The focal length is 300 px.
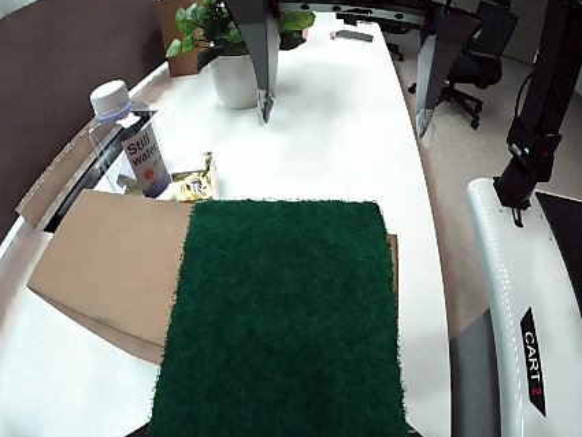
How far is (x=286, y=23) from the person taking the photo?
1.439ft

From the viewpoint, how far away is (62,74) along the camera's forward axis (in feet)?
1.43

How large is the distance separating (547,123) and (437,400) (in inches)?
14.71

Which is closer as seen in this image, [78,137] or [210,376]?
[210,376]

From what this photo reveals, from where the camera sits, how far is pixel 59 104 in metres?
0.45

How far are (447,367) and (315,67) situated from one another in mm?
770

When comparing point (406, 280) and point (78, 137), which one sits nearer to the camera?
point (406, 280)

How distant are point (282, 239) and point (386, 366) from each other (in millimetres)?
50

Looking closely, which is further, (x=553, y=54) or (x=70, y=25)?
(x=70, y=25)

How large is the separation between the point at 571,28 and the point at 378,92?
1.648ft

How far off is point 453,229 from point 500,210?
1048 mm

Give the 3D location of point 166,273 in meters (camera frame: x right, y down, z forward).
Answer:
(-0.069, 0.030, 0.156)

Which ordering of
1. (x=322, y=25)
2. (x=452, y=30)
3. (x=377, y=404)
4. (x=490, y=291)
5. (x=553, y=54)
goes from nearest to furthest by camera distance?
1. (x=377, y=404)
2. (x=452, y=30)
3. (x=553, y=54)
4. (x=490, y=291)
5. (x=322, y=25)

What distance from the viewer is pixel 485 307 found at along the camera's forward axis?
41.99 inches

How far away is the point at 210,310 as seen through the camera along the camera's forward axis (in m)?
0.08

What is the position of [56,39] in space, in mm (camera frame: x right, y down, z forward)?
(-456, -347, 388)

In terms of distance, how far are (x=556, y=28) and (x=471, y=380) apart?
691mm

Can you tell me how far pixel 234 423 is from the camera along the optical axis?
0.197 ft

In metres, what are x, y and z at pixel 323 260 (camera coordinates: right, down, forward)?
(0.010, 0.013, 0.090)

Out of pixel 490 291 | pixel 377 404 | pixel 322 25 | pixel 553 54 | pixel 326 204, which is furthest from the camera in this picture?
pixel 322 25

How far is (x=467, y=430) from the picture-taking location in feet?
1.56

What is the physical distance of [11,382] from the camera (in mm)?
234

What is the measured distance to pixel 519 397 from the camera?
0.23 m
